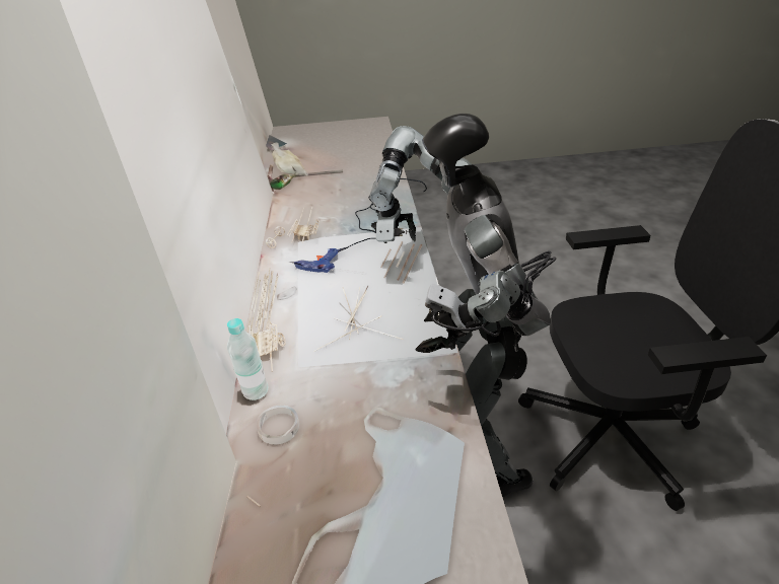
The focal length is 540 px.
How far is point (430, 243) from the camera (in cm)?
312.8
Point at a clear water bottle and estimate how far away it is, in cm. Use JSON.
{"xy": [253, 365], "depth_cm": 115.7}
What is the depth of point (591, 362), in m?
1.626
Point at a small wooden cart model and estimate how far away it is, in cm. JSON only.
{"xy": [261, 340], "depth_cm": 133.5}
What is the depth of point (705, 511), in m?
1.729
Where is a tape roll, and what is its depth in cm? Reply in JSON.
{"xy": [279, 440], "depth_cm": 110.9}
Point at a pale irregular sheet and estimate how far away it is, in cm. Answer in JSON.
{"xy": [405, 536], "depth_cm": 91.8}
